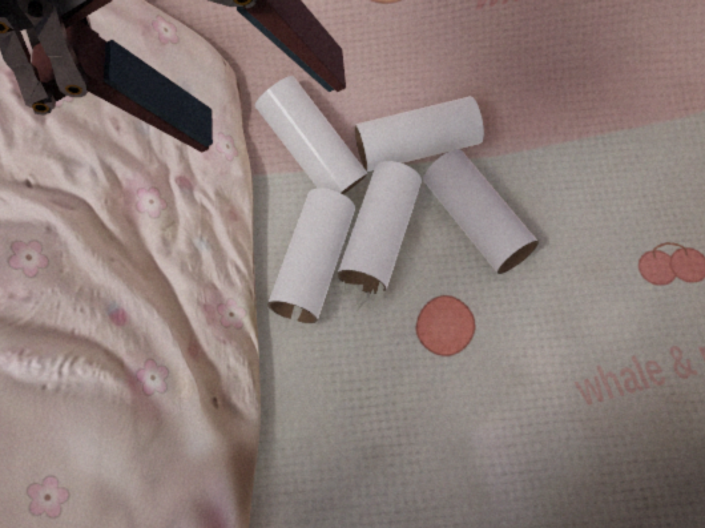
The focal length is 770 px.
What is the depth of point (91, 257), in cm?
50.7
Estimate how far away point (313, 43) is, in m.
0.293
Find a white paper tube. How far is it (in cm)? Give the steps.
Location: (458, 174)
Endpoints: (436, 159), (521, 261)
Span in the image = sqrt((521 - 436)**2 + (261 - 159)**2) = 133 px
True span ~ 10.9 cm
Depth = focal length * true span / span in the image = 770 * 10.9 / 133 = 63.1 cm
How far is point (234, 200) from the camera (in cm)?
62.1
